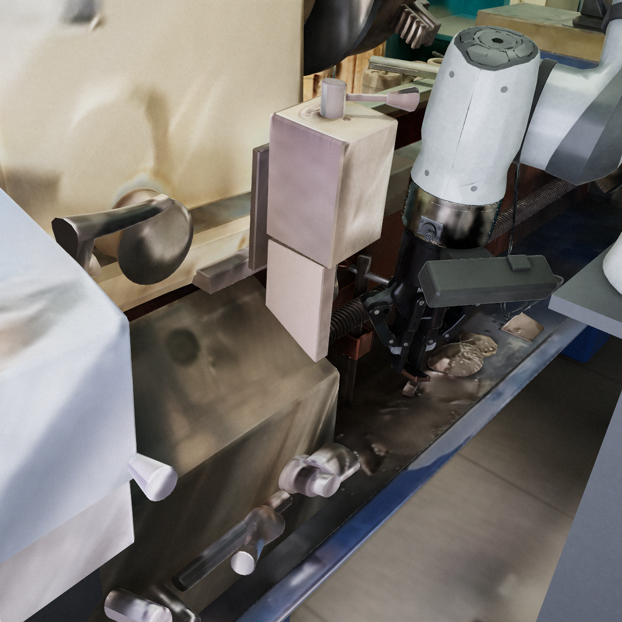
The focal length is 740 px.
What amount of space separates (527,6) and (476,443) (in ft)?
3.046

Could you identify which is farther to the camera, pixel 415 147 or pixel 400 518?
pixel 400 518

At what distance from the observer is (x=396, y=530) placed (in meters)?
1.445

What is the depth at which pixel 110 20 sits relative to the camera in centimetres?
48.7

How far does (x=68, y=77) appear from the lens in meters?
0.478

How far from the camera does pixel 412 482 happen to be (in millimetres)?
797

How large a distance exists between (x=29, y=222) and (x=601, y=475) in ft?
1.636

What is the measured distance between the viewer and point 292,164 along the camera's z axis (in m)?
0.588

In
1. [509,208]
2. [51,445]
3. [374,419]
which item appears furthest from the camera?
[509,208]

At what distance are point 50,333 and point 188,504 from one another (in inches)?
10.22

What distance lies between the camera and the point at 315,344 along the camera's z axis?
2.140 ft

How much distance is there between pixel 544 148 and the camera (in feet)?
2.198

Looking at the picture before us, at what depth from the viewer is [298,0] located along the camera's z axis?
2.030ft

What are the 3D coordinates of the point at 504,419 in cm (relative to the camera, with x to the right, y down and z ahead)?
(46.0, 25.7, 175.3)

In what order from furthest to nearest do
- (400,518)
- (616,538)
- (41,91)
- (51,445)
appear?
(400,518) > (616,538) > (41,91) > (51,445)

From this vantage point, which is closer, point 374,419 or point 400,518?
point 374,419

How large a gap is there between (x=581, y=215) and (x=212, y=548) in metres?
1.200

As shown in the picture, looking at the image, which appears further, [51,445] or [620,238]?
[620,238]

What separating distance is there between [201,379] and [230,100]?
229 mm

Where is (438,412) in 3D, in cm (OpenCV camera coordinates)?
(16.6, 13.3, 96.4)

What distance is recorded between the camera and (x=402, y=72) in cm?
125.8

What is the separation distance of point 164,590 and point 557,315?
0.833 m

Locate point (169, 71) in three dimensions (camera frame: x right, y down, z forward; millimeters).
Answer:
(-104, -176, 541)
